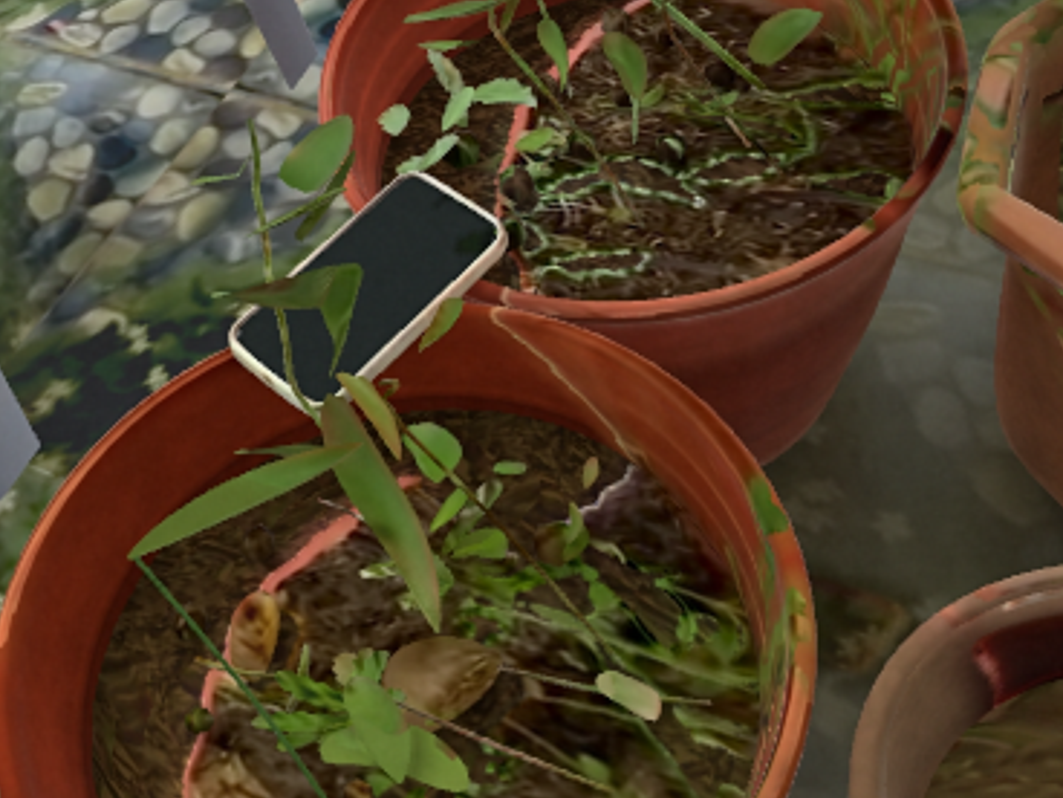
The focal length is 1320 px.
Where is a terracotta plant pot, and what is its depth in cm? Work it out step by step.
Position in the image: (784, 172)
Opposite edges: (324, 63), (966, 63)
Span in the image = 966 − 324 = 642 px
Actual span ≈ 34.5 cm
Distance from the camera = focal length × actual span ÷ span in the image = 1320 × 34.5 ÷ 642 = 70.9 cm
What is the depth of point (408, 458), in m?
0.687
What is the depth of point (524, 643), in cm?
60.7
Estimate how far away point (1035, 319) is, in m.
0.660
